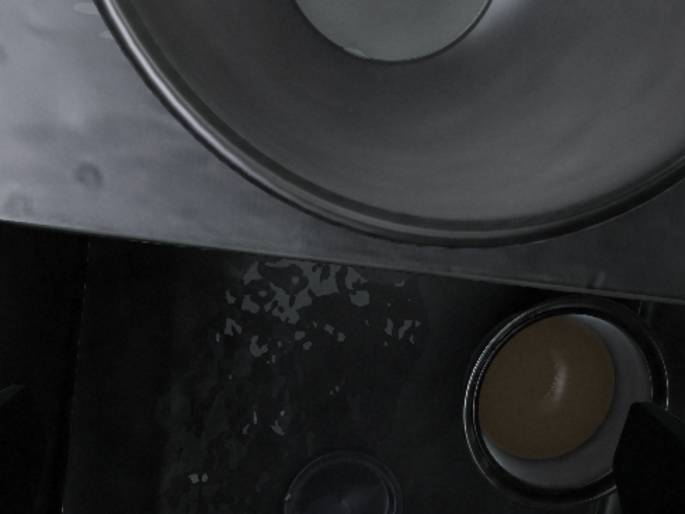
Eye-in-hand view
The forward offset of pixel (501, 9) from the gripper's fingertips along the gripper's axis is 16cm.
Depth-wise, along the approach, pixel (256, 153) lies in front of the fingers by 6cm.
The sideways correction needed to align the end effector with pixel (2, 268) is 18cm left.
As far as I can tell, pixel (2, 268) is 38cm from the camera.
